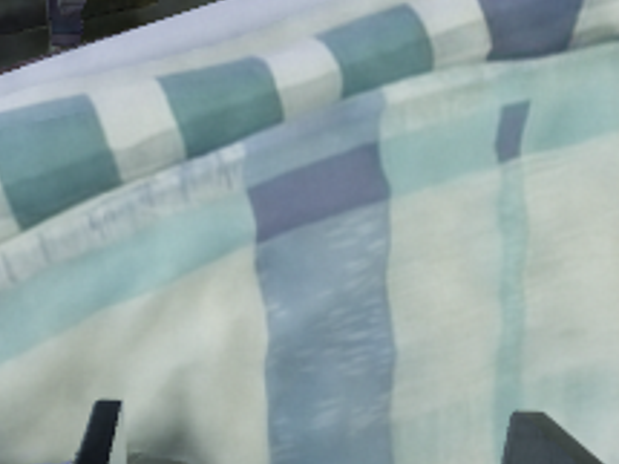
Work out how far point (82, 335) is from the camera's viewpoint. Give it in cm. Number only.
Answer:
24.4
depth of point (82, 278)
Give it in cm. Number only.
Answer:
24.1
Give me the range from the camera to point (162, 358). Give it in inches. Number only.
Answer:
10.0
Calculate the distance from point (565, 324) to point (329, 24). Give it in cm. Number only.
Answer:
16.9
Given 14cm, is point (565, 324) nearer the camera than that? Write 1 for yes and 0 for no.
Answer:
0
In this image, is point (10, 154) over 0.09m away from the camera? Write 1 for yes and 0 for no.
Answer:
1
